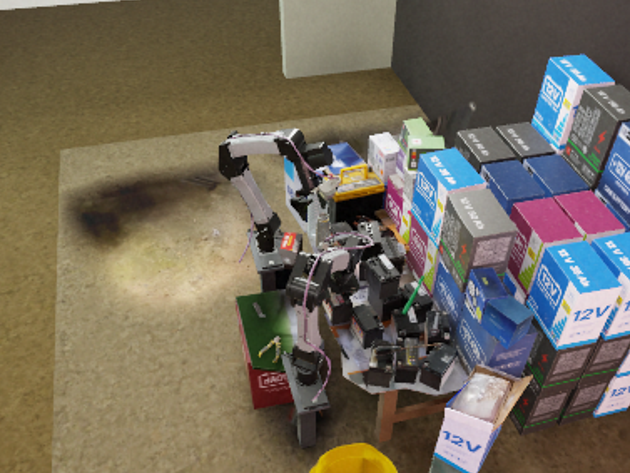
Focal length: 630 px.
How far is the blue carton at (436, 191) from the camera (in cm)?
205.4
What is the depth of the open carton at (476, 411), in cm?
184.8
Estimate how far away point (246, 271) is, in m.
2.752
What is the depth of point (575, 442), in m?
2.208
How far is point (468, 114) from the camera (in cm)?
317.9
